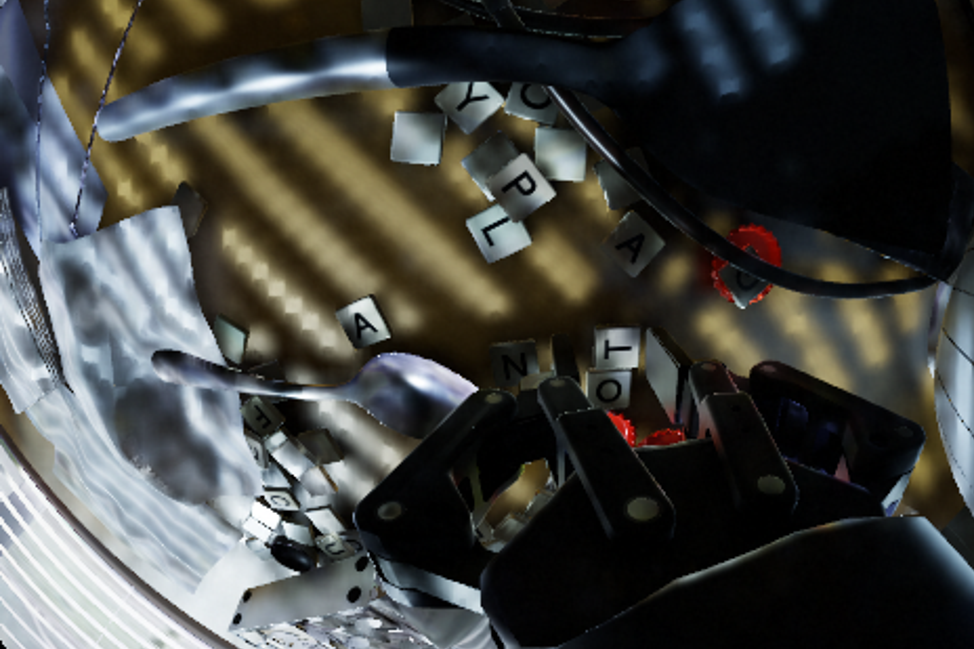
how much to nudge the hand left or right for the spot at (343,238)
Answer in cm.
10.3 centimetres left
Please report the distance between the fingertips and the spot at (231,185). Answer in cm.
17.0 centimetres
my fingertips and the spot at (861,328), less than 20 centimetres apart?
yep
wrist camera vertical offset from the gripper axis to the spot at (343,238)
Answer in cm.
4.6 centimetres up
